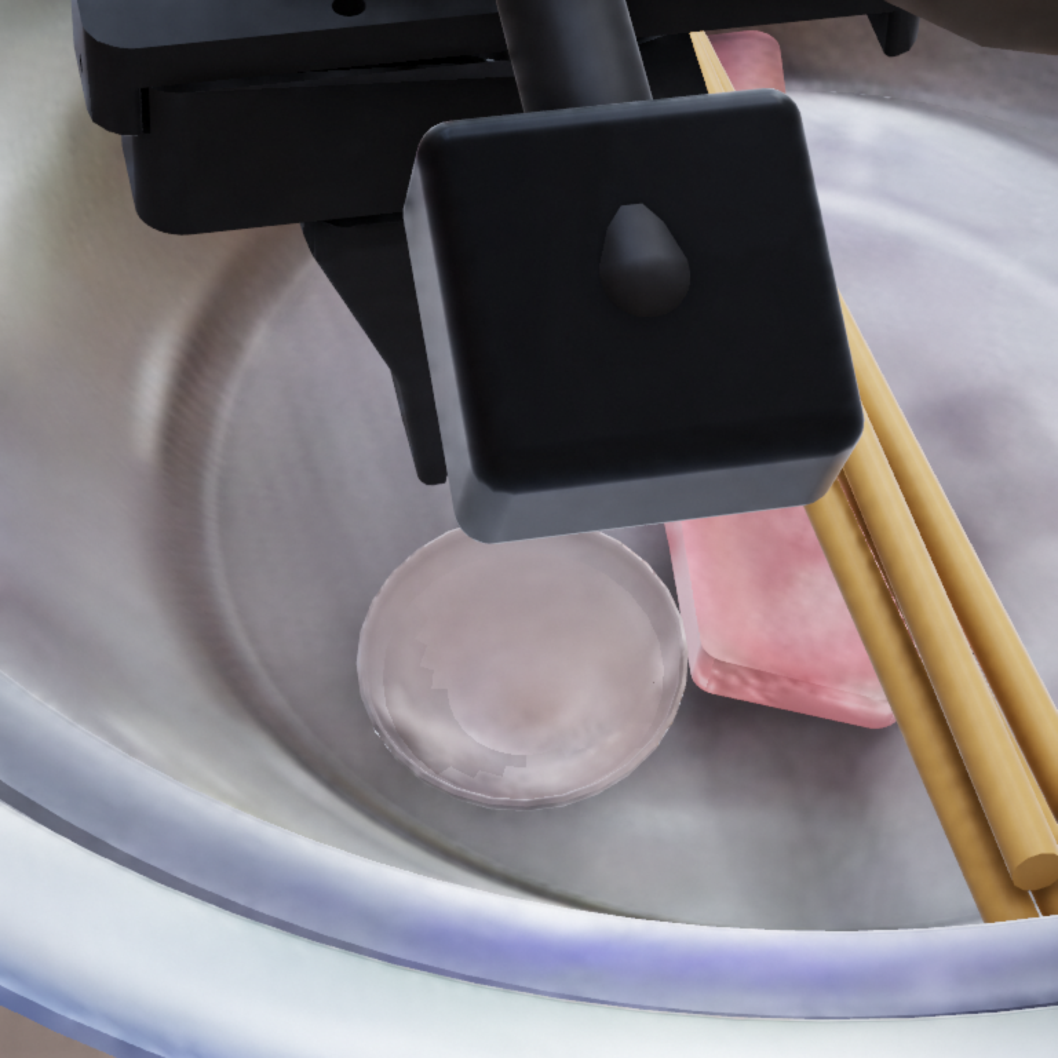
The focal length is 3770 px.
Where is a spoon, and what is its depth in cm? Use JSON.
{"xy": [467, 678], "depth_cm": 50.8}
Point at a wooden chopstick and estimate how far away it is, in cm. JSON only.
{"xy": [918, 582], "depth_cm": 48.8}
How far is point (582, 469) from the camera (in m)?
0.386
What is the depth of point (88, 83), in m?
0.440
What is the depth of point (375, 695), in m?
0.501
